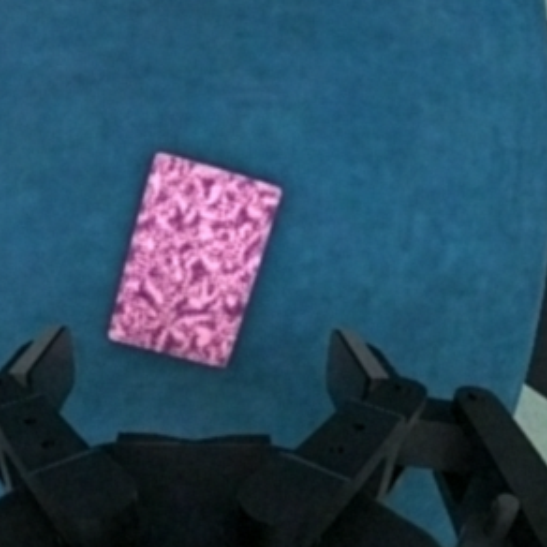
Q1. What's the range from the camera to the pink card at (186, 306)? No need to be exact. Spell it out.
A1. twenty-one centimetres

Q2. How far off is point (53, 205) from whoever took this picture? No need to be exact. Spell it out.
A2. nineteen centimetres

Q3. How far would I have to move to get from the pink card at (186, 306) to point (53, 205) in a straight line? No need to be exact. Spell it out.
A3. eight centimetres

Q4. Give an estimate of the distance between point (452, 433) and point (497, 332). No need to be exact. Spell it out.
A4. seventeen centimetres

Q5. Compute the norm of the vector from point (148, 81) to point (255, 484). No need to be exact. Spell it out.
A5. eighteen centimetres

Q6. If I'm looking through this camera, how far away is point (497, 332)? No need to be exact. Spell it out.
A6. twenty-five centimetres

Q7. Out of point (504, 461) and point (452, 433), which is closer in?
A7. point (504, 461)

